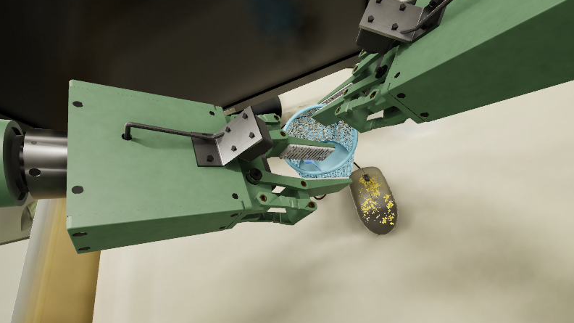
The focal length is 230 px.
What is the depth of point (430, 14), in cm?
13.0
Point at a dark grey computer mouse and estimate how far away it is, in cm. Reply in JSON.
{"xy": [373, 225], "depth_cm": 36.3}
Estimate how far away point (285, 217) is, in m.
0.207
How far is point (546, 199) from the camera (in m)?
0.331
